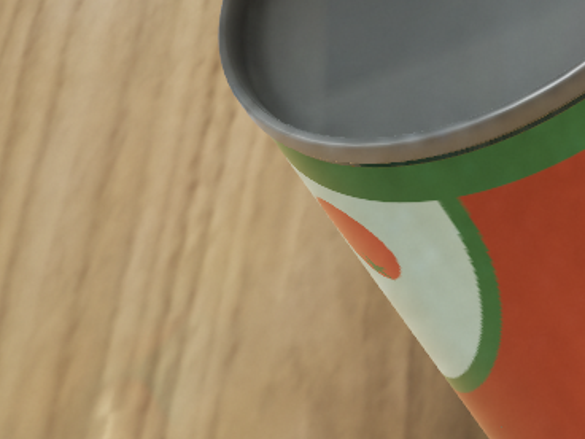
Is the point at (364, 142) further back in the scene than the point at (425, 388)? Answer yes or no.
=> no
Give me the range from the camera to the point at (558, 253). [millimeters] Answer in a sentence.
=> The distance between the lens and the point at (558, 253) is 388 millimetres.
Need depth of the point at (124, 388) from the camera. [millimeters] Answer in a sentence.
=> Along the camera's viewing axis, the point at (124, 388) is 540 millimetres out.
In this photo, does the point at (409, 207) lie less than 700 millimetres from the point the shot was taken from? Answer yes or no.
=> yes
How far from the point at (124, 388) is the point at (558, 253) (millimeters)? Answer in a sentence.
=> Measured in 3D, the distance from the point at (558, 253) to the point at (124, 388) is 164 millimetres.
What's the distance from my viewpoint to the point at (487, 415) (millimeters)? Answer in a sentence.
=> Relative to the camera, the point at (487, 415) sits at a depth of 421 millimetres.
How far is the point at (364, 142) to the point at (425, 388) (millimeters)? Answer in a sentence.
=> The real-world distance between the point at (364, 142) and the point at (425, 388) is approximately 131 millimetres.
